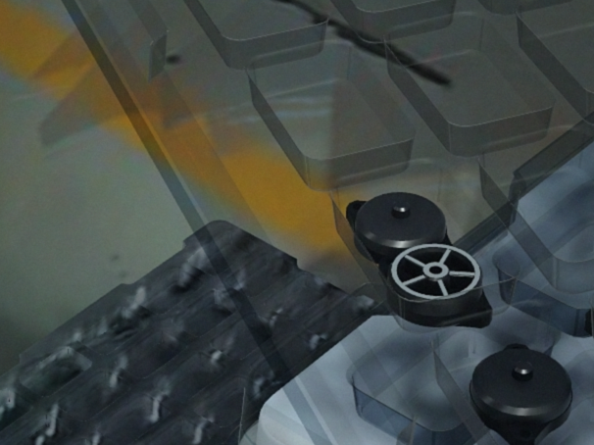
<question>Tell me the distance from the viewpoint to the spot at pixel (189, 255).</question>
<answer>4.3 ft.</answer>
<question>Checking: how far is the spot at pixel (49, 431) from my camera right now?</question>
<answer>3.9 ft.</answer>
<question>What's the straight distance from the spot at pixel (54, 346) over to the spot at pixel (189, 255)?</question>
<answer>0.4 ft.</answer>
<question>Please report the distance between the lens and the spot at pixel (127, 349).</question>
<answer>4.0 ft.</answer>
<question>Is the spot at pixel (186, 304) nearer than 2 ft to the camera or not? Reply YES or NO.</question>
<answer>NO.</answer>
